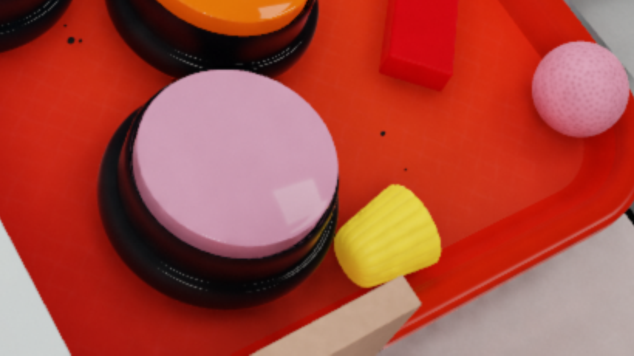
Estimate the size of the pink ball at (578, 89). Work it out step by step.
Physical span ≈ 3.9 cm
Edges: (532, 89), (628, 89)
Apparent span = 628 − 532 = 96 px
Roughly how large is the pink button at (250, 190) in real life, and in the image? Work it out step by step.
Physical span ≈ 8.3 cm
Edges: (96, 190), (338, 190)
Apparent span = 338 − 96 = 242 px
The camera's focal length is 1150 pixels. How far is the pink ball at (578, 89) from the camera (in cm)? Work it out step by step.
Distance from the camera = focal length × physical span ÷ apparent span = 1150 × 3.9 ÷ 96 = 46.7 cm
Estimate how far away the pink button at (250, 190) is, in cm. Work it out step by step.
Distance from the camera = focal length × physical span ÷ apparent span = 1150 × 8.3 ÷ 242 = 39.4 cm
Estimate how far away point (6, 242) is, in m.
0.243
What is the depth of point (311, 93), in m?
0.459
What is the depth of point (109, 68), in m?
0.433
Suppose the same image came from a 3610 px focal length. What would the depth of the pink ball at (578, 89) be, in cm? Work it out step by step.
Distance from the camera = focal length × physical span ÷ apparent span = 3610 × 3.9 ÷ 96 = 146.7 cm
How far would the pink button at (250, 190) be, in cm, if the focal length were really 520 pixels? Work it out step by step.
Distance from the camera = focal length × physical span ÷ apparent span = 520 × 8.3 ÷ 242 = 17.8 cm
